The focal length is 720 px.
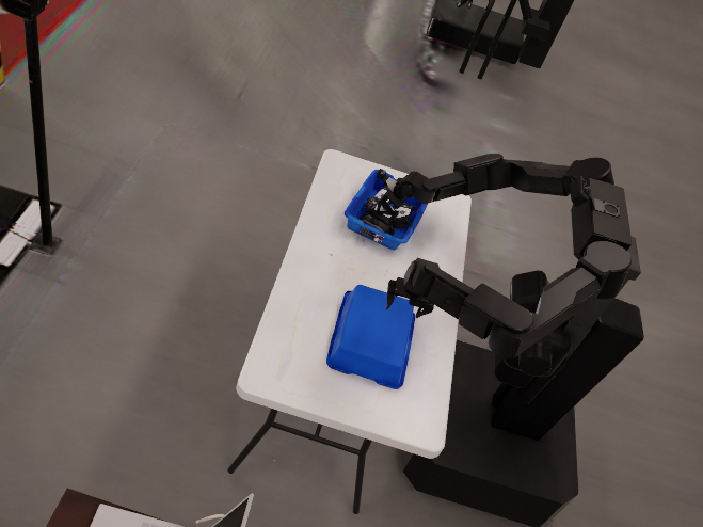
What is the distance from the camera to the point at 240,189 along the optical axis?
366.3cm

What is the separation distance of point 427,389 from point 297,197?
1829mm

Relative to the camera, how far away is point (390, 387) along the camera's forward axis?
2088mm

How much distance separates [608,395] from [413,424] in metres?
1.655

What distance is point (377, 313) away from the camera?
7.128 feet

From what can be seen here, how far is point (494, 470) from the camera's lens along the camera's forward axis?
2589 mm

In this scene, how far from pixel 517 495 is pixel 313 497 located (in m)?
0.739

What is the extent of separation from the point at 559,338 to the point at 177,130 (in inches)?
95.94

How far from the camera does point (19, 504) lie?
2.325 m

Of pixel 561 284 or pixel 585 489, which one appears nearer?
pixel 561 284

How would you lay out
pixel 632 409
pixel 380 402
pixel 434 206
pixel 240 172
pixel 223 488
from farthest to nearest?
1. pixel 240 172
2. pixel 632 409
3. pixel 434 206
4. pixel 223 488
5. pixel 380 402

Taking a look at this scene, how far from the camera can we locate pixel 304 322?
2181 mm

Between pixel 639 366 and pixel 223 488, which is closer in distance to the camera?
pixel 223 488

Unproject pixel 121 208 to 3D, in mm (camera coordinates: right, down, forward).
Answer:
(-1090, -260, 3356)

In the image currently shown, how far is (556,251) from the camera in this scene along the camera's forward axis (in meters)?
3.970

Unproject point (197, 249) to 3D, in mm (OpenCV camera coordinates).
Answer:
(-714, -67, 3304)

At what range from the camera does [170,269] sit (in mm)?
3177
